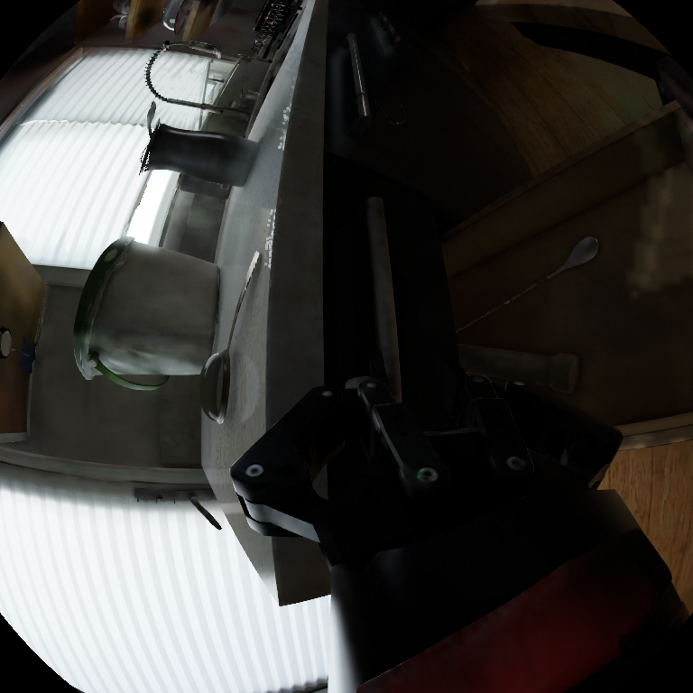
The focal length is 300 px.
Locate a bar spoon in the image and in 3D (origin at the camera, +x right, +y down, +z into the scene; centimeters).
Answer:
(587, 248), at (27.0, -10.9, 24.8)

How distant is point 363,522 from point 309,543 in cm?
11.5

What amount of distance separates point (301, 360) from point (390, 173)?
243 millimetres

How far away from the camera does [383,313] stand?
0.647ft

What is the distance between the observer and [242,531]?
0.21m

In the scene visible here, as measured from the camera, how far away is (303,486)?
7.5 centimetres

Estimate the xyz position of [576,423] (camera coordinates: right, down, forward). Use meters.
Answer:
(0.083, 0.028, 0.085)

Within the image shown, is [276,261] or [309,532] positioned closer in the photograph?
[309,532]

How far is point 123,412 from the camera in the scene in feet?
1.92

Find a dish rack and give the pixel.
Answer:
[283, 13]

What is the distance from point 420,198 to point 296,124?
17.2cm

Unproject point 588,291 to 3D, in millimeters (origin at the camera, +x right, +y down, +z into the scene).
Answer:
(266, -61, 252)

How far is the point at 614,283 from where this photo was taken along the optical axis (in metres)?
0.22

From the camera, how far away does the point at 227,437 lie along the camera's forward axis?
271 millimetres

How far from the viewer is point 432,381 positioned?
253mm

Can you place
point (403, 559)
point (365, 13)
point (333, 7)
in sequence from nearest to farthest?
1. point (403, 559)
2. point (333, 7)
3. point (365, 13)

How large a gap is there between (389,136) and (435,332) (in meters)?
0.26

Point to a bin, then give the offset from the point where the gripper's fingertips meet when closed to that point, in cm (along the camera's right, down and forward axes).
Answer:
[154,331], offset (-30.7, -3.2, 19.8)

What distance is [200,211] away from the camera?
782mm

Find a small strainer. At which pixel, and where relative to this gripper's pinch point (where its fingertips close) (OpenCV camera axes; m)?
(207,382), offset (-0.156, 0.020, 0.074)

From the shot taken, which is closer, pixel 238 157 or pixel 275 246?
pixel 275 246
